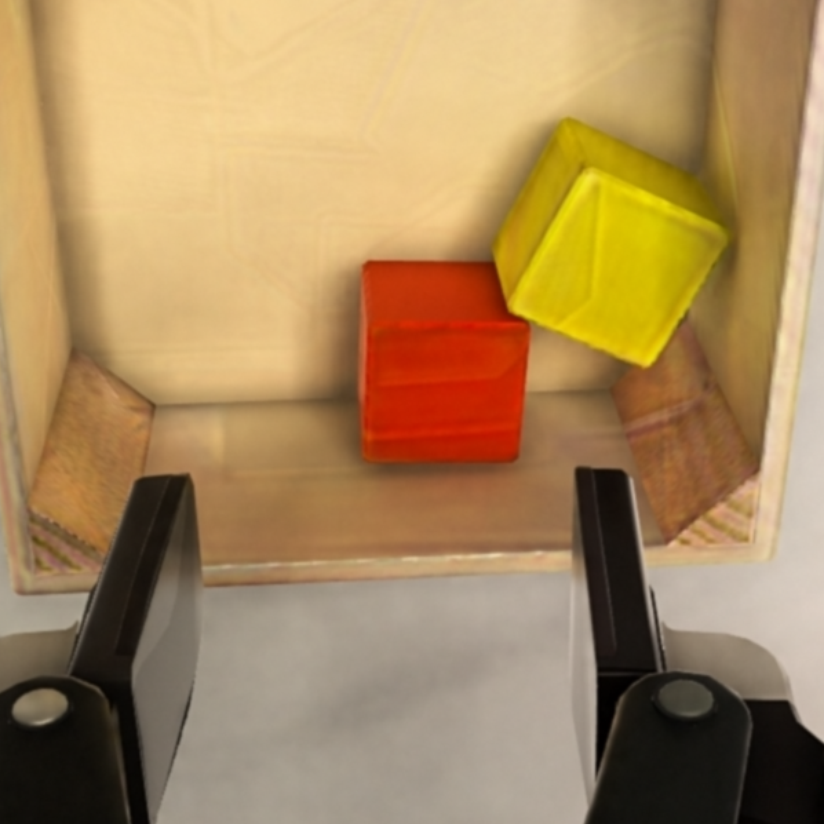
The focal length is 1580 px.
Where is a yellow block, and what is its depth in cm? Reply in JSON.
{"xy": [595, 248], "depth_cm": 27.5}
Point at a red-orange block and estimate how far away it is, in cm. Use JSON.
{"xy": [448, 389], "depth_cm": 28.5}
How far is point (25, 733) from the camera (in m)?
0.14
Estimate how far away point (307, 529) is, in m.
0.28
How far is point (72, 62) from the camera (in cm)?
28.0
